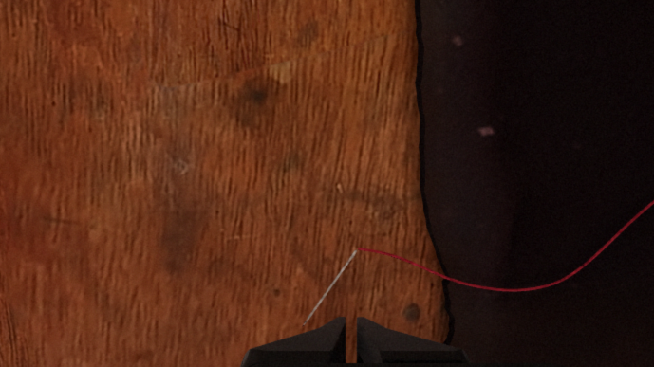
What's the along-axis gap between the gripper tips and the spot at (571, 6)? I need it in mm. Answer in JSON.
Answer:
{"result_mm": 9}
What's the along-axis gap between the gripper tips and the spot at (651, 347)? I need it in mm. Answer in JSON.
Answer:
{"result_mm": 16}
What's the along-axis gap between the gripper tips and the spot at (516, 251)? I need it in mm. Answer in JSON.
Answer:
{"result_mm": 16}
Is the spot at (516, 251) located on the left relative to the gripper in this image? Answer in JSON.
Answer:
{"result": false}
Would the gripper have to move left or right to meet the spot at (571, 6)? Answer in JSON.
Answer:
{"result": "right"}
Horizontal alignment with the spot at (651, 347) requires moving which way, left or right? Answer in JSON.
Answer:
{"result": "right"}
